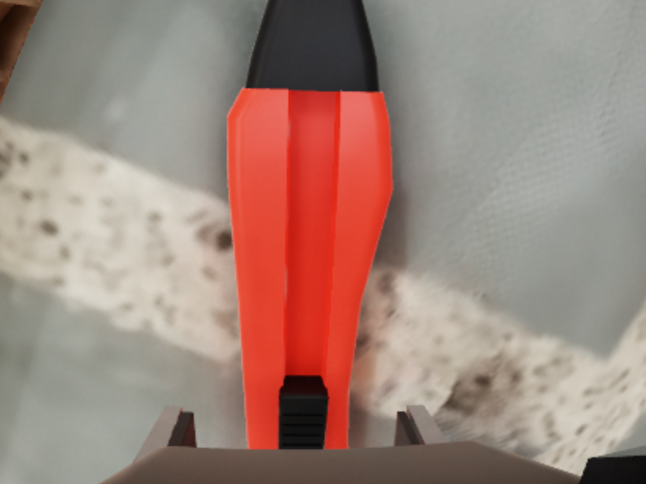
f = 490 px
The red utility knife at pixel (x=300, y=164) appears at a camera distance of 10.2 cm.
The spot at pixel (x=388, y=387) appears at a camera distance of 13.8 cm.
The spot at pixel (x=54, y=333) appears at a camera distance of 12.5 cm.
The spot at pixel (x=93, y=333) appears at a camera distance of 12.6 cm.
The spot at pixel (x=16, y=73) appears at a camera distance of 9.9 cm.
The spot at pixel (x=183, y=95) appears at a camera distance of 10.5 cm.
